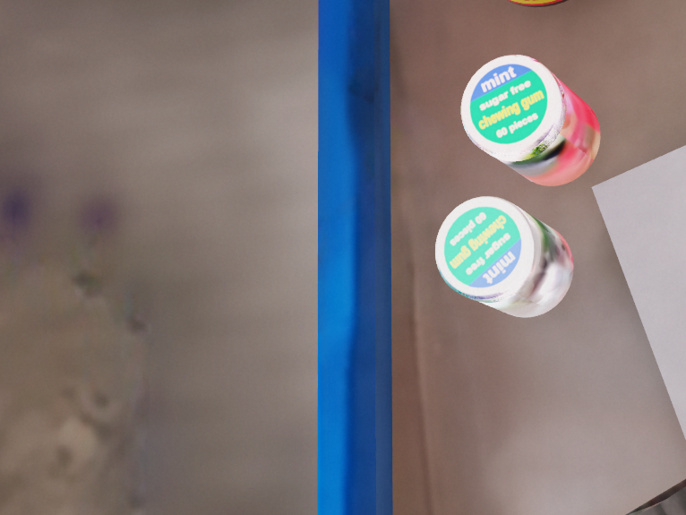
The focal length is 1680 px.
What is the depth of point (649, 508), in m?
0.373
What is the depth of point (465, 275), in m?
0.826
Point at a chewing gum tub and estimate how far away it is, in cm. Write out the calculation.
Pixel: (531, 125)
Opposite edges: (503, 162), (558, 79)
Span in pixels = √((558 − 503)² + (162 − 79)²) = 100 px
Actual span ≈ 5.0 cm
Distance from the camera = focal length × actual span ÷ span in pixels = 1680 × 5.0 ÷ 100 = 84.0 cm
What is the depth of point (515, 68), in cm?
83.0
